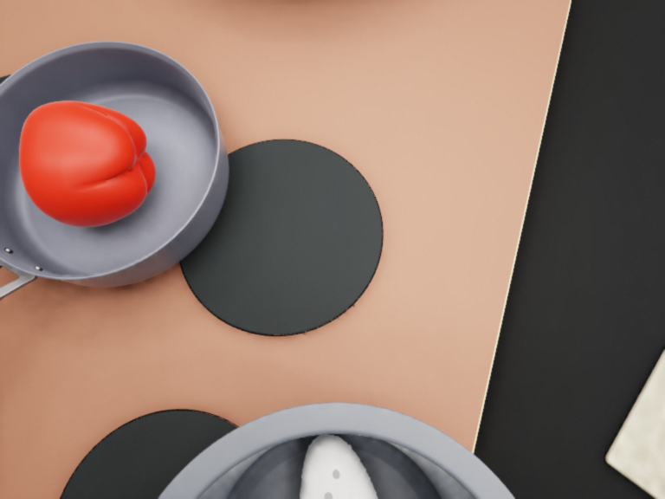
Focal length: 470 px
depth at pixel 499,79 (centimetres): 26
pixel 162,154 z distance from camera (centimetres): 25
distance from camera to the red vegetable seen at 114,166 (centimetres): 20
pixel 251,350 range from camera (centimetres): 22
